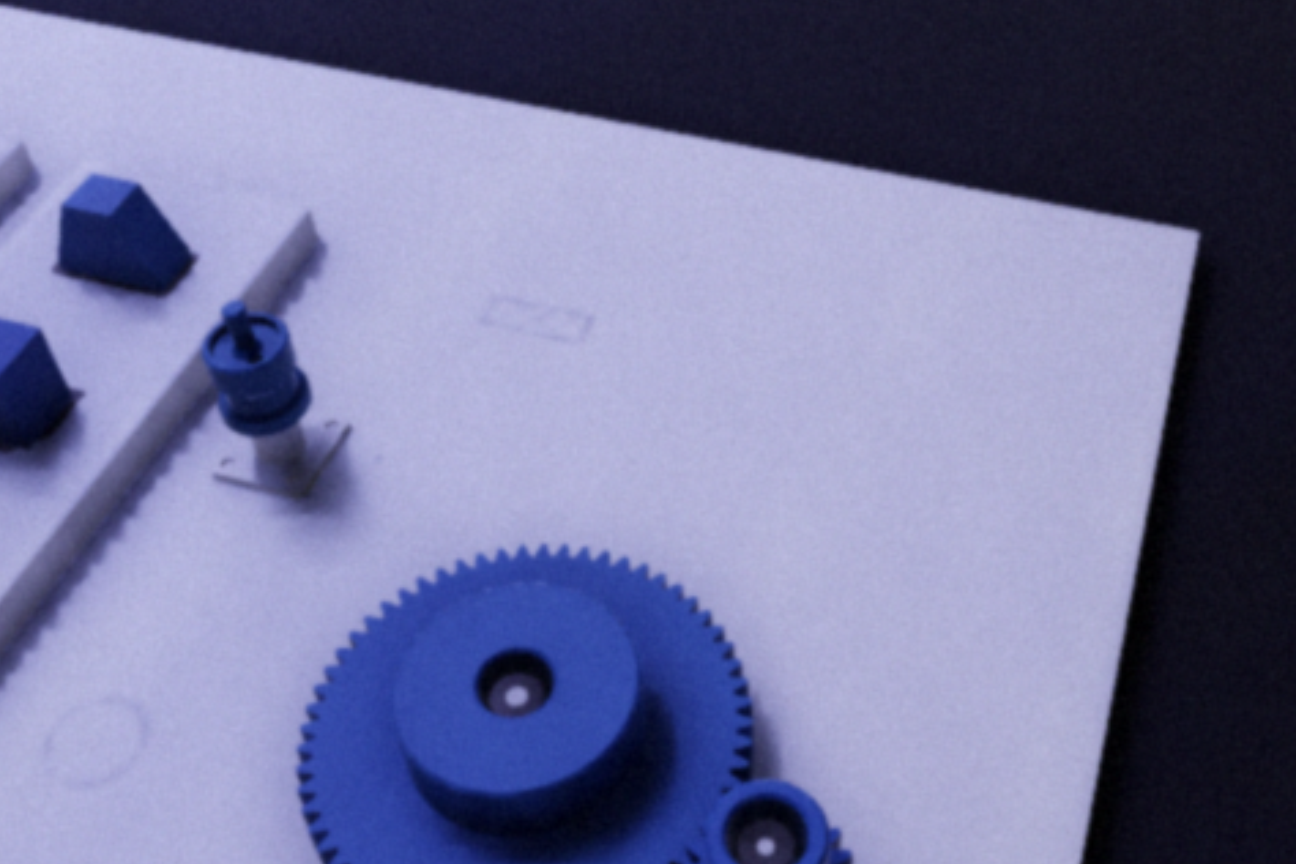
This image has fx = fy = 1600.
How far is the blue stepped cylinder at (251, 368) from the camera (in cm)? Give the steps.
True size ~ 1.3 cm
Edges: (213, 384), (294, 350)
Size in the image = sqrt((294 - 213)**2 + (384 - 350)**2) = 88 px
Depth = focal length * true size / size in the image = 1600 * 1.3 / 88 = 23.6 cm
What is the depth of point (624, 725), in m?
0.208
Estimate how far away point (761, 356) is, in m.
0.284
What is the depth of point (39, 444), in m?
0.260
